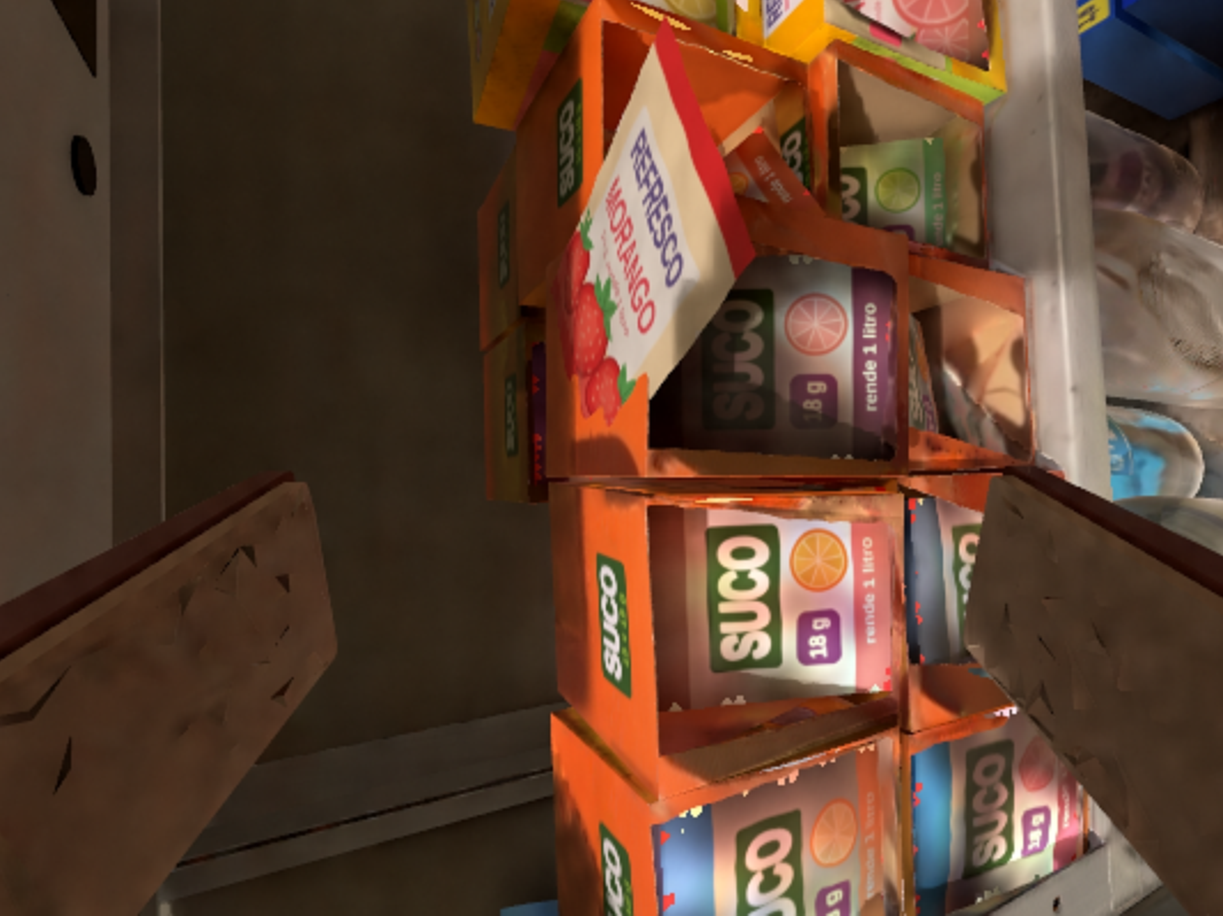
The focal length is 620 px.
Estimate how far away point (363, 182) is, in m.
0.429
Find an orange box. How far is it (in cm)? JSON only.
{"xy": [664, 604], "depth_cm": 21.5}
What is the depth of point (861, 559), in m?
0.226
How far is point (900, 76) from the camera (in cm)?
27.5
